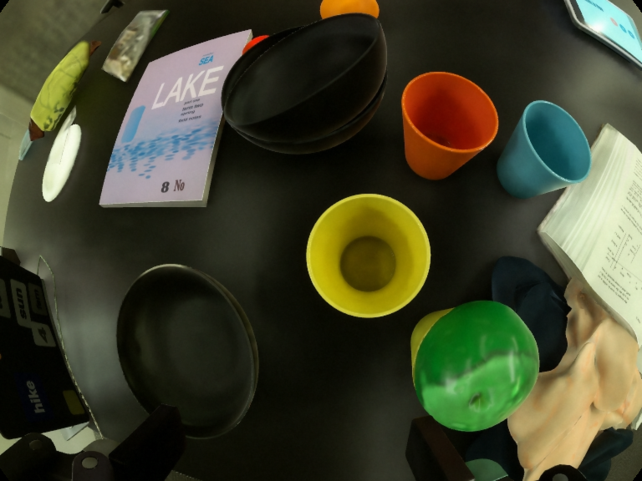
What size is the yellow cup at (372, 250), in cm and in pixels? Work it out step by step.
Actual size ≈ 7.8 cm
Edges: (324, 299), (412, 212)
Size in pixels = sqrt((412 - 324)^2 + (299 - 212)^2) = 124 px
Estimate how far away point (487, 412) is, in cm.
9.7
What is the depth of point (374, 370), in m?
0.228
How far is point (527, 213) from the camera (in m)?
0.224
